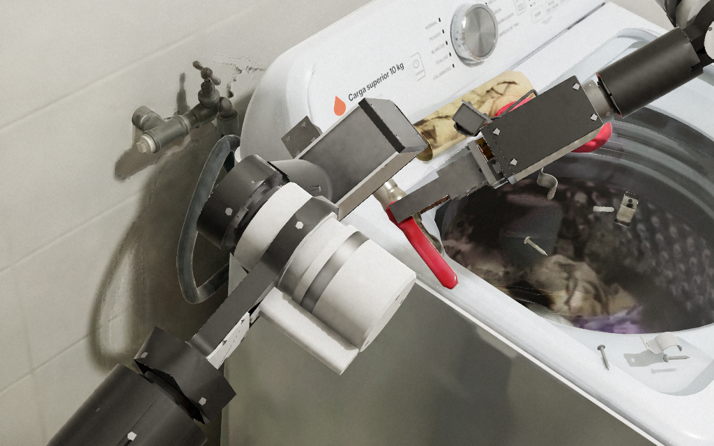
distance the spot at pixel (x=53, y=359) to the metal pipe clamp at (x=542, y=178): 2 feet
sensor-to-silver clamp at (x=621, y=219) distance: 4 feet
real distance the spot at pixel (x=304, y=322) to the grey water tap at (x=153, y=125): 3 feet
